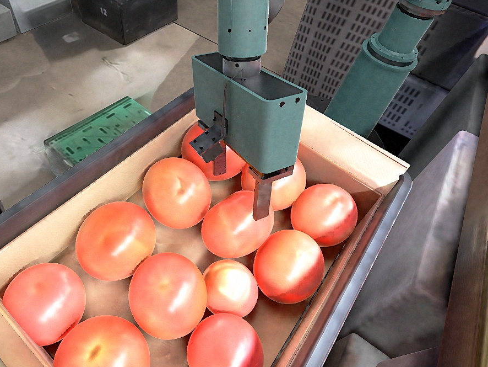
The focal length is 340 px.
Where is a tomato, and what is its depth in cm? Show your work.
Position in the image: (317, 211)
Endpoints: (299, 196), (352, 231)
Span in the image = sqrt((352 - 299)^2 + (231 - 196)^2) = 64 px
Physical span: about 8.4 cm
Distance from the camera = focal length * physical span / span in the image = 340 * 8.4 / 64 = 44.6 cm
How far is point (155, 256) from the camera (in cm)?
40.3
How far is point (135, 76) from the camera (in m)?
1.838
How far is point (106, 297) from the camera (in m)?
0.420
